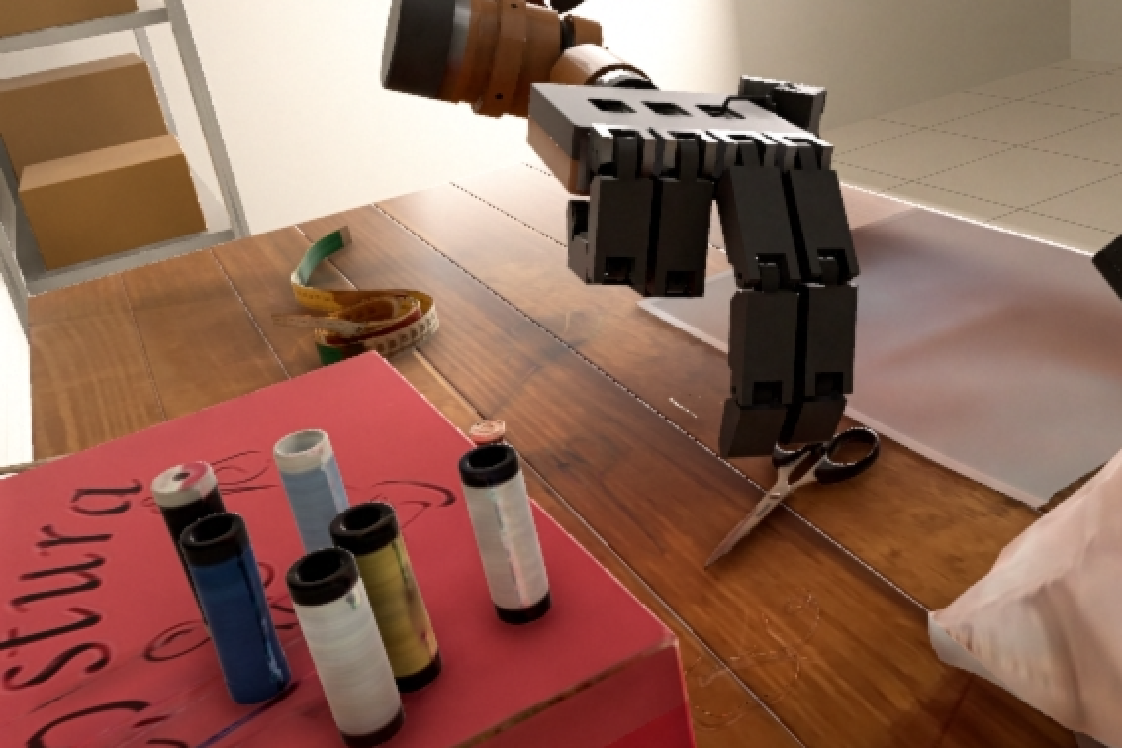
How wide is the white thread spool @ (517, 578) from the gripper's point of view?
About 0.018 meters
If you measured from the camera, would the coiled measuring tape or the dark blue thread spool @ (256, 638) be closer?
The dark blue thread spool
Estimate the distance from the camera to the white thread spool @ (517, 578).
About 0.348 meters
How long is the white thread spool @ (517, 578)?
About 0.058 meters
What's your best estimate of how long the dark blue thread spool @ (256, 638) is?
About 0.059 meters
How far back from the lens is the black-handled scissors @ (790, 460)?
About 0.615 meters
